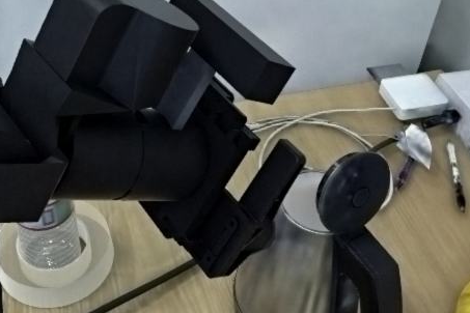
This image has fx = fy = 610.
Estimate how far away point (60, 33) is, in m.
0.293
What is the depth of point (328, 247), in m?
0.551
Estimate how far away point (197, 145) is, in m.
0.377
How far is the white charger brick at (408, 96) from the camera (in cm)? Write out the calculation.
True size ≈ 8.8 cm
Edge pixels: (385, 100), (441, 92)
Apparent size = sqrt((441 - 385)^2 + (100 - 92)^2) = 57 px
Distance from the camera = focal length * true size / apparent size = 610 * 8.8 / 57 = 94.2 cm
